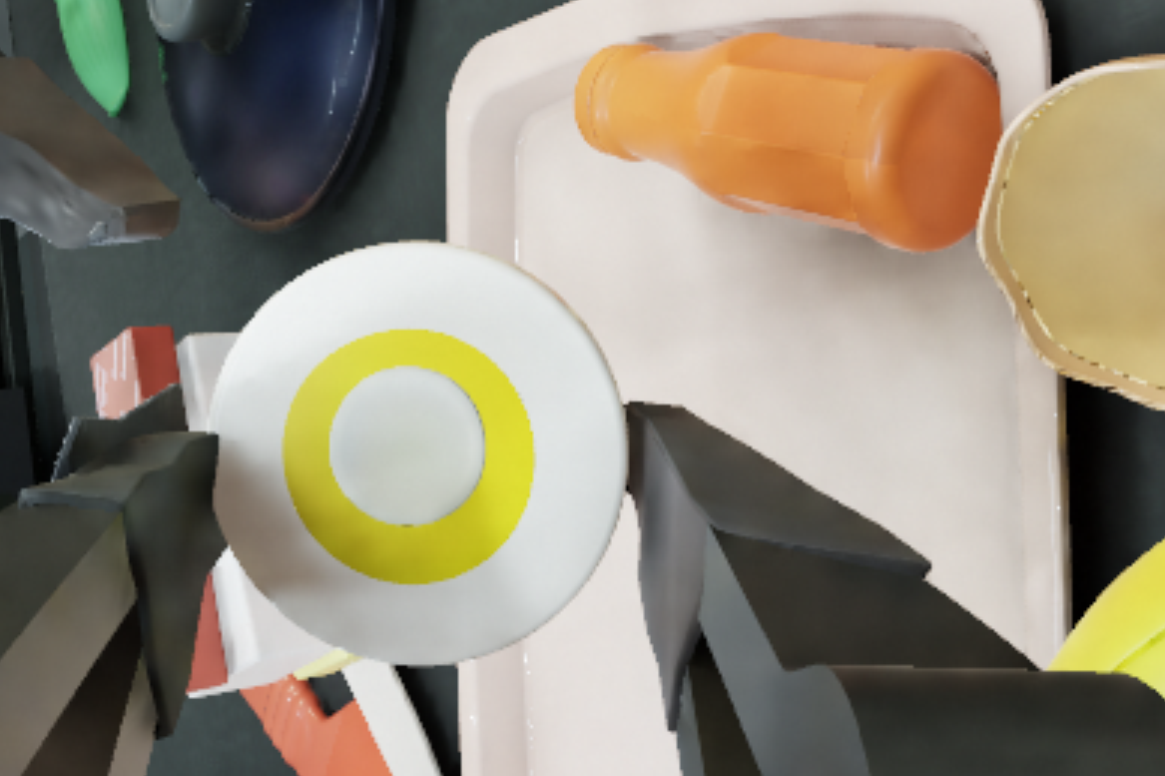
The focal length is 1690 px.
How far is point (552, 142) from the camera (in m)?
0.34
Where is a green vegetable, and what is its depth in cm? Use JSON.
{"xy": [88, 7], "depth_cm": 52.1}
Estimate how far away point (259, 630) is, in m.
0.34
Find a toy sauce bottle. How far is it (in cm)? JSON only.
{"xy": [864, 115], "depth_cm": 23.4}
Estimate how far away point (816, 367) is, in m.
0.28
